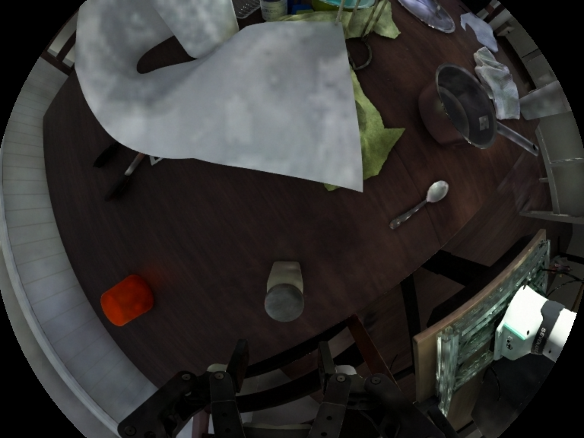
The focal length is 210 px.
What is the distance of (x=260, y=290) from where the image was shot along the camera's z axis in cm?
30.9

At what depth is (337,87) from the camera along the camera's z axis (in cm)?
20.5

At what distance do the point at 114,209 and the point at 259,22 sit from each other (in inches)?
18.14

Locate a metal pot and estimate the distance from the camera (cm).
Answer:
(463, 119), 27.8 cm

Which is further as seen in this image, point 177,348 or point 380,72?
point 177,348

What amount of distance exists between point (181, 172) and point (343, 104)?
257 mm

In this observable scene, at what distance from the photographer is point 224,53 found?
7.96 inches

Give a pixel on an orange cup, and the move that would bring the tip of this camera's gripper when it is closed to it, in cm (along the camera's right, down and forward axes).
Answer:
(131, 304), offset (-26.0, 4.7, 11.8)

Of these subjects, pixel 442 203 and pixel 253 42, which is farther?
pixel 442 203

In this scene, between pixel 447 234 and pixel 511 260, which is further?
pixel 511 260

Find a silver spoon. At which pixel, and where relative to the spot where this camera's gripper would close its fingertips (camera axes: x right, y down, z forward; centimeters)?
[435,196], offset (25.3, -13.4, 16.2)

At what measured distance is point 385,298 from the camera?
3.624 feet

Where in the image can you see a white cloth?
[499,111]

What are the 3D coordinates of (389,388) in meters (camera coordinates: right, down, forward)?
(0.049, 0.086, 0.071)

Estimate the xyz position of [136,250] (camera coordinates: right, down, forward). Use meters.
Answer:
(-0.286, 0.058, 0.303)

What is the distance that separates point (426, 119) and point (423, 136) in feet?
0.114

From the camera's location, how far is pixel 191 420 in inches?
13.22

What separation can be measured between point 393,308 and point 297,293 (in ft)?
3.970

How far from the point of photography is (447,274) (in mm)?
538

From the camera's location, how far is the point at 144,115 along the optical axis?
163mm

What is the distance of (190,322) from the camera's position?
0.314 meters
